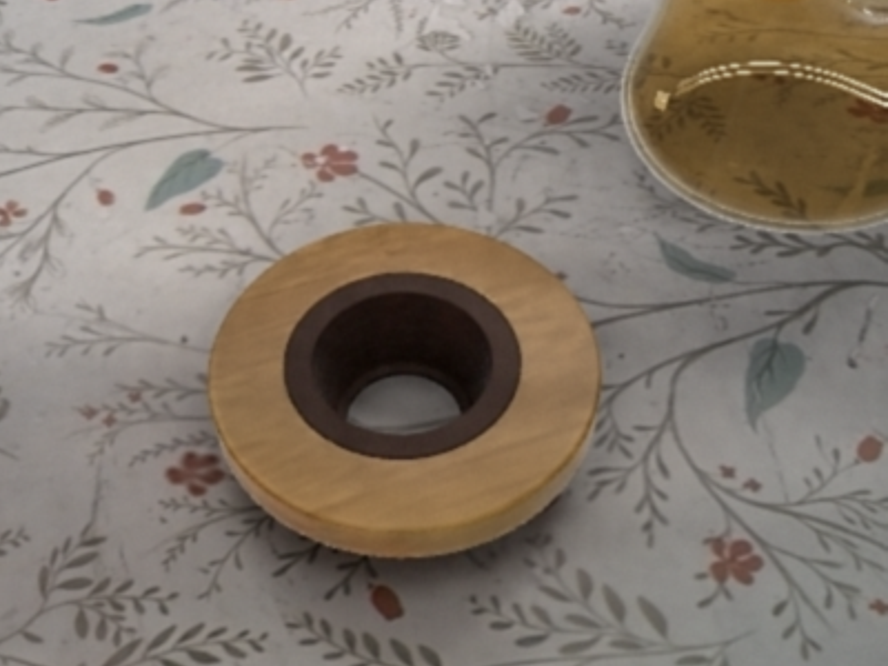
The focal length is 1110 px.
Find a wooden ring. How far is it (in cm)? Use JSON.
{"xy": [385, 309], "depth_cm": 30.3}
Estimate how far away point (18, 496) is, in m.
0.30
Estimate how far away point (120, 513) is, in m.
0.29
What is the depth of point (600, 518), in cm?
28.2
